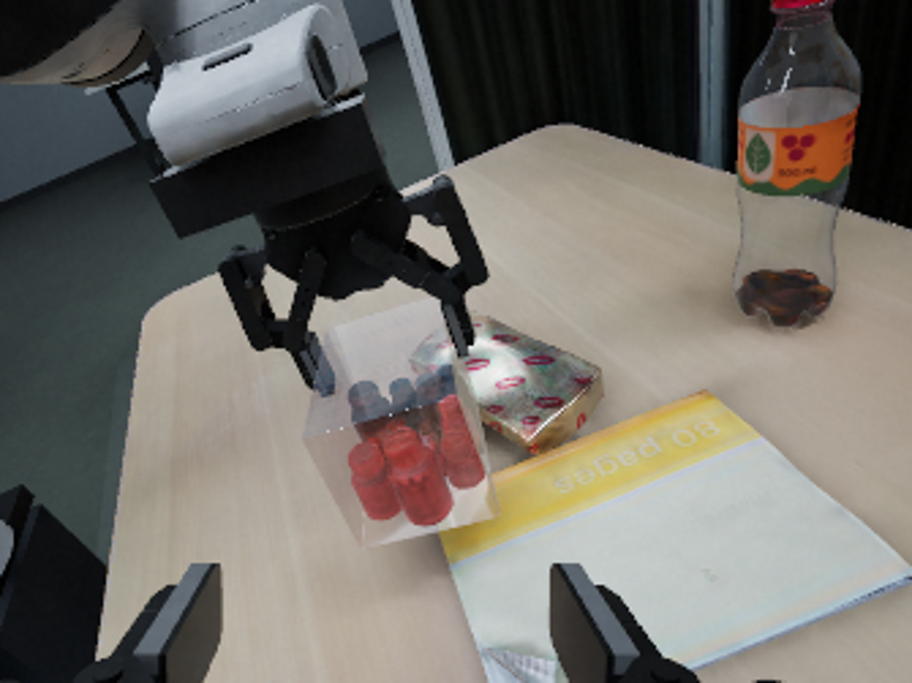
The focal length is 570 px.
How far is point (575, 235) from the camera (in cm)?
61.8
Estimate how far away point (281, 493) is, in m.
0.454
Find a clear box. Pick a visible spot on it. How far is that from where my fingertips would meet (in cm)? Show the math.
Where the fingertips would meet: pixel (385, 584), depth ≈ 15.4 cm
Clear box: pixel (371, 393), depth ≈ 29.4 cm
Ahead = object depth - fingertip depth = 29.4 - 15.4 = 14.0 cm
Right of the fingertips ≈ -0.7 cm
Down from the fingertips ≈ -3.0 cm
Total distance = √(ahead² + right² + down²) = √(14.0² + (-0.7)² + (-3.0)²) = 14.3 cm
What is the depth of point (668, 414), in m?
0.388
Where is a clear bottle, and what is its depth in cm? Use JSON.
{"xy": [818, 110], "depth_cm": 32.7}
